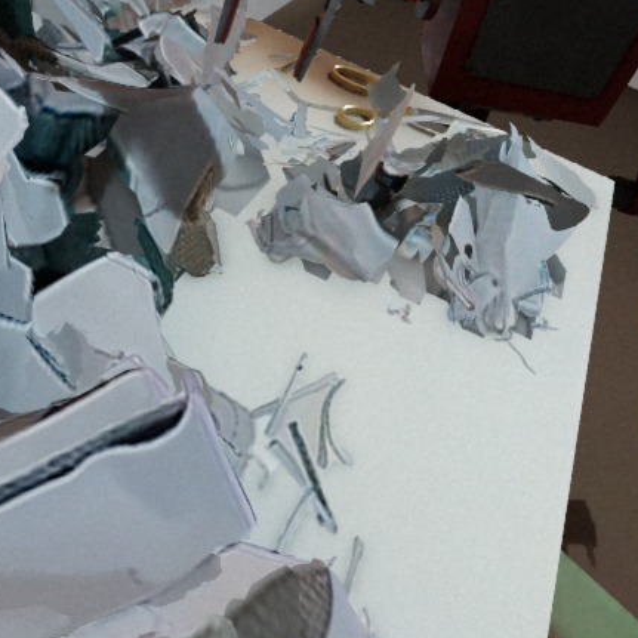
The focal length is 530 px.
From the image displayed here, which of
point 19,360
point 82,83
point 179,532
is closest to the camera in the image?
point 179,532

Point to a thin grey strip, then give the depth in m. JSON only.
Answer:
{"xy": [339, 381], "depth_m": 0.399}

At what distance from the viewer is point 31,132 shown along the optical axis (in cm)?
36.3

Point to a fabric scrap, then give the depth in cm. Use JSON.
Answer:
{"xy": [110, 74], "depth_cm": 44.4}

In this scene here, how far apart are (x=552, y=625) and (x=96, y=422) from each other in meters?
1.078

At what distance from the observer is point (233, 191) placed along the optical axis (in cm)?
48.0

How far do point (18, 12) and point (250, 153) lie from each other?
20.3cm

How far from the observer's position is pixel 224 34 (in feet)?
1.141

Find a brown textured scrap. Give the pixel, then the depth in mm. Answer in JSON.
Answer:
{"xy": [197, 249], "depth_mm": 437}

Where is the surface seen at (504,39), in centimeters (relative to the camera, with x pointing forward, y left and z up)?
(67.7, -26.6, 40.4)

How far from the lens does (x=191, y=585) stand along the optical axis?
22.2 cm

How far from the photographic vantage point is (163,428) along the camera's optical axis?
0.917 ft

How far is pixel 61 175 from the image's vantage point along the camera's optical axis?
37.9 cm

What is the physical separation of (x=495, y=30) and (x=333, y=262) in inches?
19.29

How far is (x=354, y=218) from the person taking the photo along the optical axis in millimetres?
435

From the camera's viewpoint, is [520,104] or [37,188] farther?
[520,104]

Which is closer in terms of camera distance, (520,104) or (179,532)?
(179,532)

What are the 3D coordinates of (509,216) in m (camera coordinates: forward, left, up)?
(0.408, -0.159, 0.086)

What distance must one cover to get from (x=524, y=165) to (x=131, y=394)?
349 millimetres

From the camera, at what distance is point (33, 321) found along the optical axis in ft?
1.053
